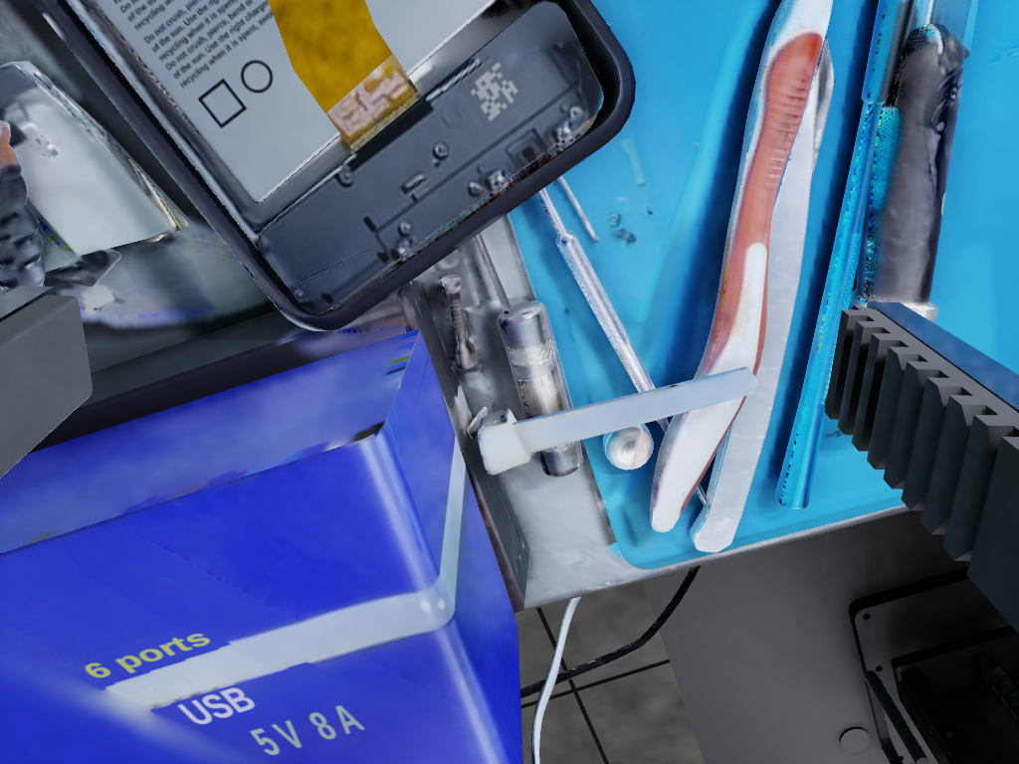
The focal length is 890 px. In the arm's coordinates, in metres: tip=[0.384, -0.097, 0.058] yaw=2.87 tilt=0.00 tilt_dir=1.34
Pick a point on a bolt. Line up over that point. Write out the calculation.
Bolt: pixel (462, 355)
Where the gripper would land: (476, 207)
Error right in the picture ≈ -0.003 m
Error up in the picture ≈ -0.040 m
Picture right, in the arm's axes = (cos(yaw), sin(yaw)) = (cos(2.87), sin(2.87)) = (-0.963, 0.268)
Picture up, in the arm's axes = (-sin(yaw), cos(yaw)) = (-0.268, -0.963)
Move = error right · picture right + error up · picture up = -0.003 · (-0.963, 0.268) + (-0.040) · (-0.268, -0.963) = (0.014, 0.038) m
Target = tip + move = (0.384, -0.097) + (0.014, 0.038) = (0.398, -0.059) m
Length of the move = √(0.014² + 0.038²) = 0.040 m
Lined up before the move (within 0.02 m)? 0.040 ≥ 0.02, so no
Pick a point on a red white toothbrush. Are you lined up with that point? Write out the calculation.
Red white toothbrush: pixel (756, 205)
Where the gripper would land: (476, 207)
Error right in the picture ≈ 0.060 m
Error up in the picture ≈ -0.001 m
Picture right, in the arm's axes = (cos(yaw), sin(yaw)) = (cos(2.87), sin(2.87)) = (-0.963, 0.268)
Picture up, in the arm's axes = (-sin(yaw), cos(yaw)) = (-0.268, -0.963)
Move = error right · picture right + error up · picture up = 0.060 · (-0.963, 0.268) + (-0.001) · (-0.268, -0.963) = (-0.058, 0.017) m
Target = tip + move = (0.384, -0.097) + (-0.058, 0.017) = (0.326, -0.080) m
Length of the move = √((-0.058)² + 0.017²) = 0.060 m
Lined up (within 0.02 m)? 0.060 ≥ 0.02, so no
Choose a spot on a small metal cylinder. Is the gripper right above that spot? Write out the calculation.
Small metal cylinder: pixel (533, 341)
Where the gripper would land: (476, 207)
Error right in the picture ≈ 0.013 m
Error up in the picture ≈ -0.035 m
Picture right, in the arm's axes = (cos(yaw), sin(yaw)) = (cos(2.87), sin(2.87)) = (-0.963, 0.268)
Picture up, in the arm's axes = (-sin(yaw), cos(yaw)) = (-0.268, -0.963)
Move = error right · picture right + error up · picture up = 0.013 · (-0.963, 0.268) + (-0.035) · (-0.268, -0.963) = (-0.003, 0.037) m
Target = tip + move = (0.384, -0.097) + (-0.003, 0.037) = (0.381, -0.060) m
Length of the move = √((-0.003)² + 0.037²) = 0.037 m
Lined up (within 0.02 m)? 0.037 ≥ 0.02, so no
